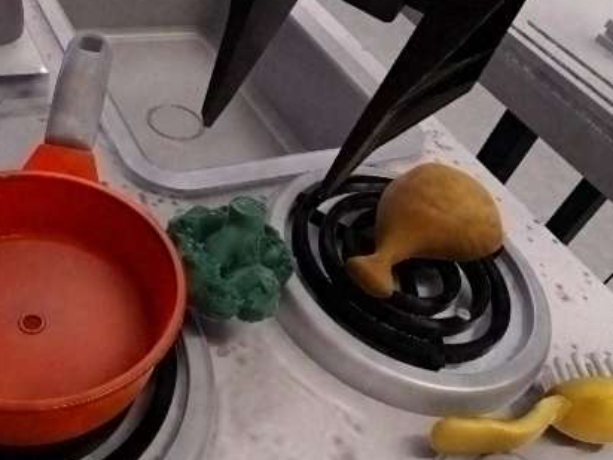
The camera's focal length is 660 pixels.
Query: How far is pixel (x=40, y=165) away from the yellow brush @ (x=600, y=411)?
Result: 0.217 meters or so.
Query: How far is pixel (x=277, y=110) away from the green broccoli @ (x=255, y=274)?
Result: 0.268 meters or so.
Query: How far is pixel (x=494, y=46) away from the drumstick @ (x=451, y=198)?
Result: 0.059 meters or so.
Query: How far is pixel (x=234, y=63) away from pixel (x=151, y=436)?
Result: 0.134 meters or so.
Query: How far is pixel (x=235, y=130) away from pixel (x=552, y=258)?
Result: 0.220 meters or so.
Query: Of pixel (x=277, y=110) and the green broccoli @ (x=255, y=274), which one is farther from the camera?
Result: The more distant is pixel (x=277, y=110).
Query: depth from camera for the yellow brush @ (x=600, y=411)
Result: Somewhere near 0.258 meters.
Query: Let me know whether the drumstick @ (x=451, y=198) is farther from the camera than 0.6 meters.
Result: No.
